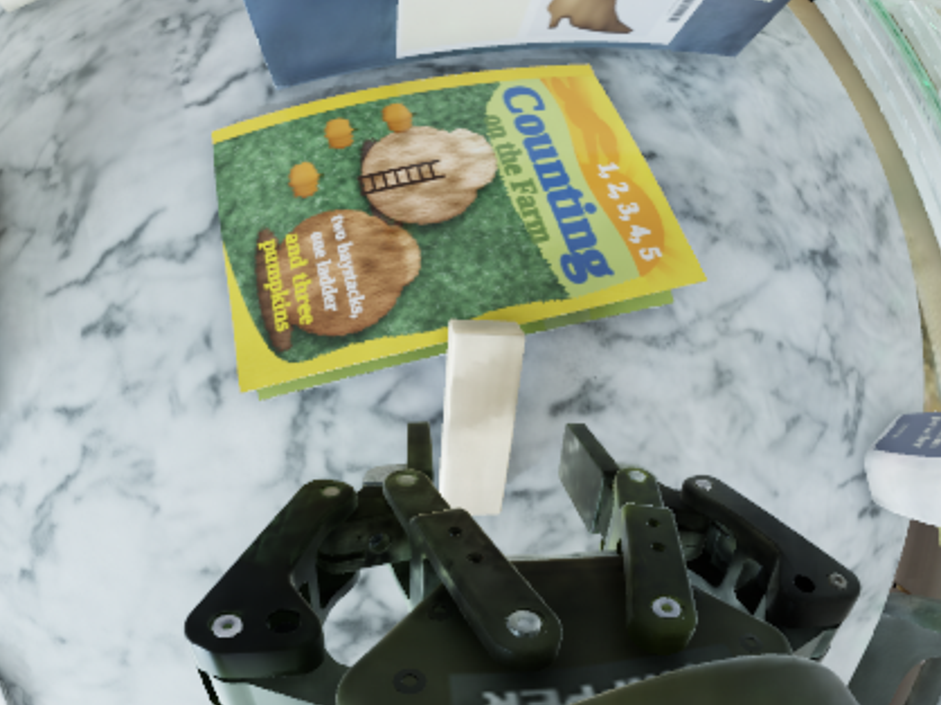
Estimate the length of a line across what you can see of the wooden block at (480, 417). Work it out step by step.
Real span ≈ 2.6 cm
Endpoints: (443, 415), (514, 419)
Span in the image = √((514 − 443)² + (419 − 415)²) = 71 px
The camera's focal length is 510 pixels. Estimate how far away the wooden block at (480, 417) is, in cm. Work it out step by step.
Depth = focal length × real span ÷ span in the image = 510 × 2.6 ÷ 71 = 18.7 cm
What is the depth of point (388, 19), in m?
0.169
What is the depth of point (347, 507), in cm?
11.5
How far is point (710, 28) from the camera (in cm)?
19.0
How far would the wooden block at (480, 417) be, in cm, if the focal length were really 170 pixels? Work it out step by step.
Depth = focal length × real span ÷ span in the image = 170 × 2.6 ÷ 71 = 6.2 cm
